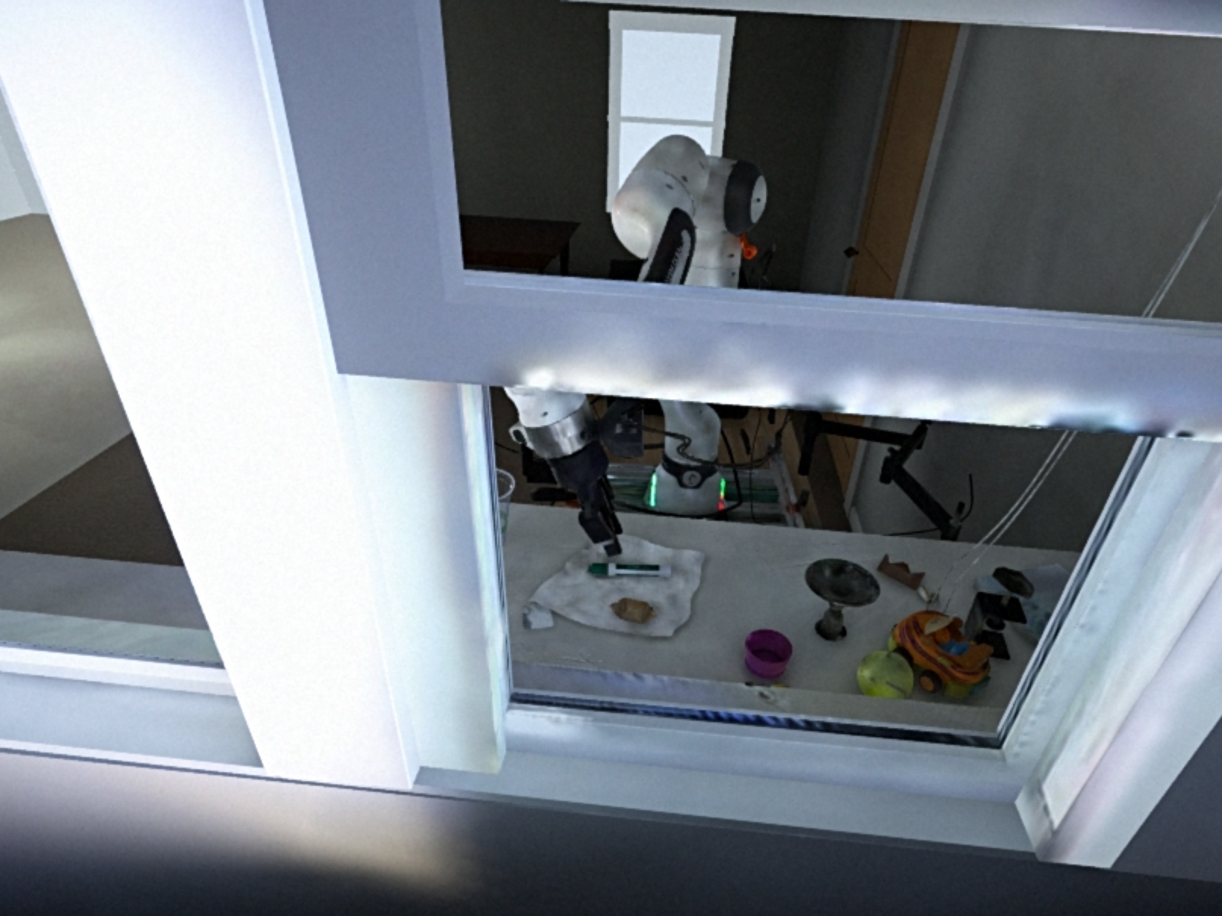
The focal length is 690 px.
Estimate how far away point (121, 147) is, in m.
0.36
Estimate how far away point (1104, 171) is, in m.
1.37
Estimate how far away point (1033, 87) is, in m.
1.70
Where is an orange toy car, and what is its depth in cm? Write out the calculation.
Position in the image: (936, 635)
Edges: (918, 681), (960, 632)
Size in pixels = sqrt((960 - 918)**2 + (681 - 632)**2) = 65 px
True size ~ 8.5 cm
Distance from the camera = focal length * true size / size in pixels = 690 * 8.5 / 65 = 90.2 cm
